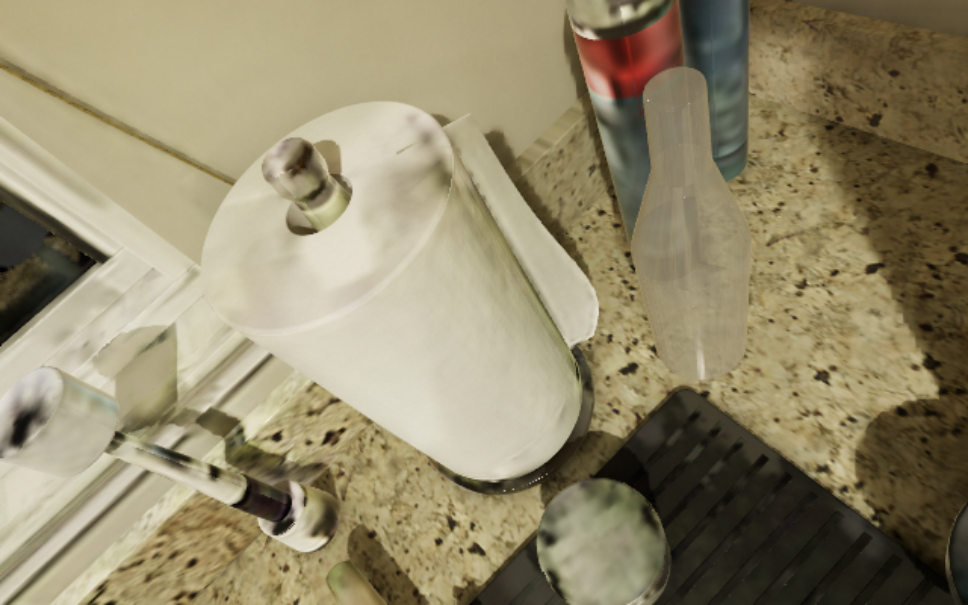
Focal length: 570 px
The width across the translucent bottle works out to 6.8 centimeters.
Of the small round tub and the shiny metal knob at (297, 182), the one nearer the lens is the shiny metal knob.
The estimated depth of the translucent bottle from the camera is 34.3 centimeters.
